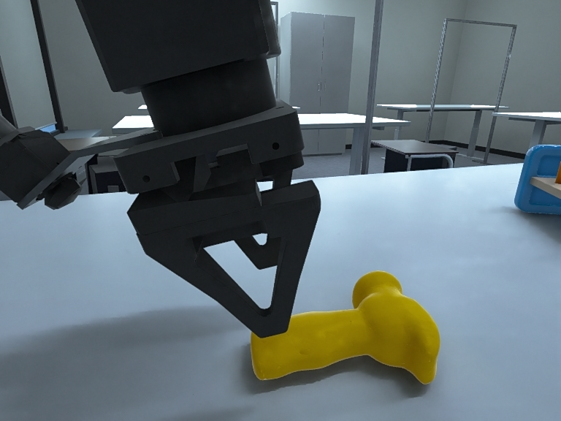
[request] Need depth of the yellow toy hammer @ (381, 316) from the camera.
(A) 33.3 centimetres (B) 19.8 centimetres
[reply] (B) 19.8 centimetres
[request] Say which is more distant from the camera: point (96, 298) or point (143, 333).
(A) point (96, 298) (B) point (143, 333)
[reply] (A) point (96, 298)
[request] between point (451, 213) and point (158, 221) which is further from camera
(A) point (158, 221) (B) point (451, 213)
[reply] (B) point (451, 213)
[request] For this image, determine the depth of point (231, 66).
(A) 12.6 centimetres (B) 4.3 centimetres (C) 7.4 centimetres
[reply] (A) 12.6 centimetres
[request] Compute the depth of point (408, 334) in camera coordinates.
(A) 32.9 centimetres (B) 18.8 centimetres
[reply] (B) 18.8 centimetres
